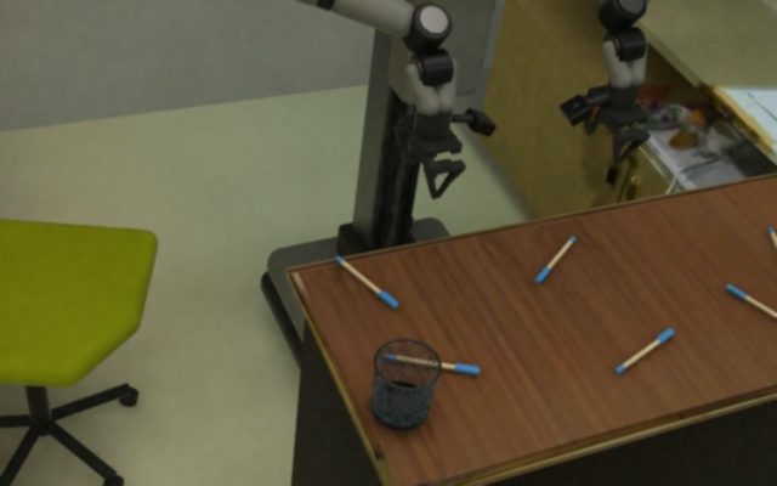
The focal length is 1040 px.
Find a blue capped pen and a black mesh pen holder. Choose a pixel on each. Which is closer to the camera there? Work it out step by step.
Blue capped pen: at (392, 304), depth ≈ 161.2 cm
Black mesh pen holder: at (398, 413), depth ≈ 145.9 cm
Comparison: 145.9 < 161.2
Answer: black mesh pen holder
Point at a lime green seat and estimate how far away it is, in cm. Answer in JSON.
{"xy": [73, 283], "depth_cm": 195.2}
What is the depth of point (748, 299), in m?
1.714
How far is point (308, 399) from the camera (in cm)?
177.7
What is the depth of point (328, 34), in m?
3.239
